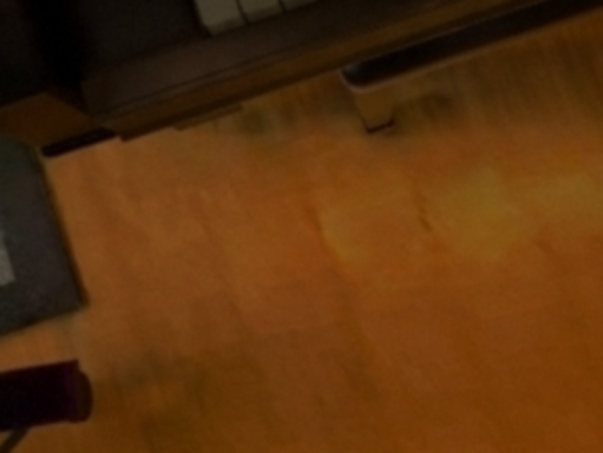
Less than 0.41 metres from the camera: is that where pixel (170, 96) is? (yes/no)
no
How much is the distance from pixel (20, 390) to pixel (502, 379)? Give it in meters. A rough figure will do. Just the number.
0.6
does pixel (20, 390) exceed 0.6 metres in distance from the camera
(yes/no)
yes
